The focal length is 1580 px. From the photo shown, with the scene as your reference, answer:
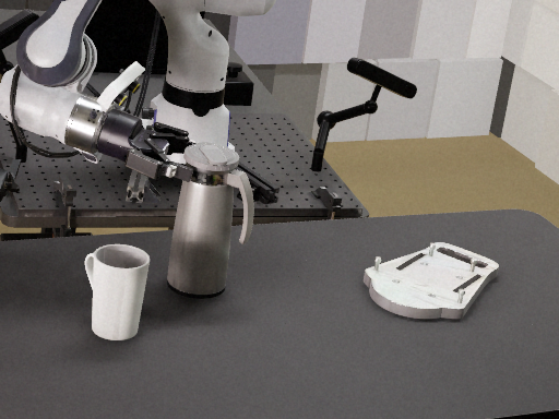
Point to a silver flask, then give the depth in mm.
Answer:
(212, 223), 2500 mm

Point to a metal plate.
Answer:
(452, 273)

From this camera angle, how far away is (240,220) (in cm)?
291.2

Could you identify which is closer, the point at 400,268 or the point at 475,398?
the point at 475,398

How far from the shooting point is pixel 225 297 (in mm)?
2565

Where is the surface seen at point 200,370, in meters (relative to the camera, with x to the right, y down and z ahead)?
(-0.117, 0.238, 2.337)

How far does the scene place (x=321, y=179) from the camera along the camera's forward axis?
3.085 meters

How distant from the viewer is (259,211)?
2.912 meters

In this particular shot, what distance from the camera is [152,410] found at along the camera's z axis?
2.216m

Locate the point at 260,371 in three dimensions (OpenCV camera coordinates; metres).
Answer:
(-0.028, 0.242, 2.357)

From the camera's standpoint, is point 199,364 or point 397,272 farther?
point 397,272

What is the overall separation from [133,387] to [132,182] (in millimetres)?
673

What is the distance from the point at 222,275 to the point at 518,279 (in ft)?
1.822

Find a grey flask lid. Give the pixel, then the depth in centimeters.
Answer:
(206, 156), 247.1 centimeters

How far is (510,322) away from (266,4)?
2.372ft

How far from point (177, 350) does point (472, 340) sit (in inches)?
19.20

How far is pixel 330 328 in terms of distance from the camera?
2511 millimetres

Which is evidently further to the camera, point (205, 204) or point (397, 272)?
point (397, 272)

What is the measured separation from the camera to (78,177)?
2.930 m

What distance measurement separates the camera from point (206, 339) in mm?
2426

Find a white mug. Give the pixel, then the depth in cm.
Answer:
(113, 302), 235.3 cm
